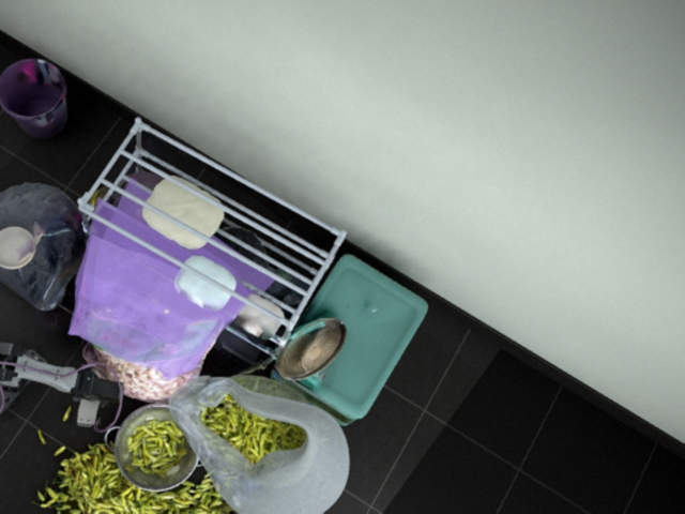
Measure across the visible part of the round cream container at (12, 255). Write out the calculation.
Physical size ≈ 12.2 cm
Edges: (12, 227), (12, 268)
Size in pixels = 268 - 227 = 41 px
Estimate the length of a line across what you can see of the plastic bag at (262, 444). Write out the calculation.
Physical size ≈ 44.4 cm
Edges: (189, 444), (346, 444)
Size in pixels = 346 - 189 = 157 px
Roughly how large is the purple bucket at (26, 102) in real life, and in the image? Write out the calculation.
Physical size ≈ 25.2 cm
Edges: (9, 65), (64, 126)
Size in pixels = √((64 - 9)² + (126 - 65)²) = 82 px
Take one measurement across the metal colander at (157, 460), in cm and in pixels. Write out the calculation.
Physical size ≈ 24.4 cm
Edges: (130, 413), (173, 488)
Size in pixels = √((173 - 130)² + (488 - 413)²) = 86 px
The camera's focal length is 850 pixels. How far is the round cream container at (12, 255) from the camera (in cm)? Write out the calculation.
Depth = focal length · physical size / size in pixels = 850 · 12.2 / 41 = 252.9 cm
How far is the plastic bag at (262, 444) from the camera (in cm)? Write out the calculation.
Depth = focal length · physical size / size in pixels = 850 · 44.4 / 157 = 240.4 cm
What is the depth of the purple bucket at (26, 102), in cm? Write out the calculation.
Depth = focal length · physical size / size in pixels = 850 · 25.2 / 82 = 261.2 cm
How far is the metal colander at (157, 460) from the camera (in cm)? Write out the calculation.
Depth = focal length · physical size / size in pixels = 850 · 24.4 / 86 = 241.2 cm
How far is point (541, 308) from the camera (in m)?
2.28
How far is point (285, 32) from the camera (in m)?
1.80
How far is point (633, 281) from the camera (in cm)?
188.0
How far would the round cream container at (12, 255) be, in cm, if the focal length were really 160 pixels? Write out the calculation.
Depth = focal length · physical size / size in pixels = 160 · 12.2 / 41 = 47.6 cm
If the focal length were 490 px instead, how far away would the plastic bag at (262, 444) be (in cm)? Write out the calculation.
Depth = focal length · physical size / size in pixels = 490 · 44.4 / 157 = 138.6 cm
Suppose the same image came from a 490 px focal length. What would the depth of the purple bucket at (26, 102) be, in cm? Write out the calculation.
Depth = focal length · physical size / size in pixels = 490 · 25.2 / 82 = 150.6 cm
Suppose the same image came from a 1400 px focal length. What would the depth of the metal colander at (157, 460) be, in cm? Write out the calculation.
Depth = focal length · physical size / size in pixels = 1400 · 24.4 / 86 = 397.2 cm
